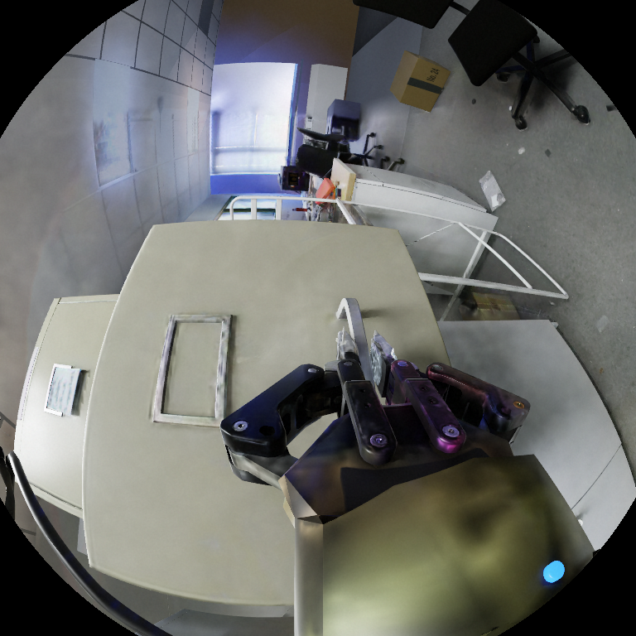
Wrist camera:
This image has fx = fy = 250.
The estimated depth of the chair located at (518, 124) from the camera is 0.713 m.
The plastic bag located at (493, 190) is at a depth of 1.073 m.
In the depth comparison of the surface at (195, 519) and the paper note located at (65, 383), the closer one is the surface at (195, 519).
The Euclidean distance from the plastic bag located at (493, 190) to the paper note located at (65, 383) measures 1.844 m.
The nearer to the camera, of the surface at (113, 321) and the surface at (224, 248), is the surface at (113, 321).
